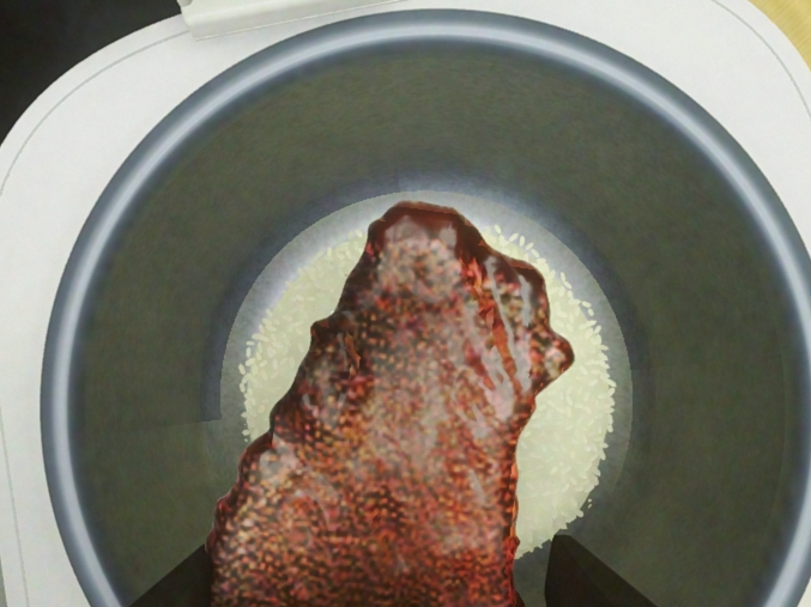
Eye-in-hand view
Query: How much should the hand move in the plane perpendicular to the gripper's axis to point right at the rice cooker inner pot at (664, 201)?
Result: right: 8.6 centimetres and up: 4.4 centimetres
Query: From the tips of the fingers, how far forward along the approach axis is the rice cooker inner pot?
Result: approx. 10.5 centimetres
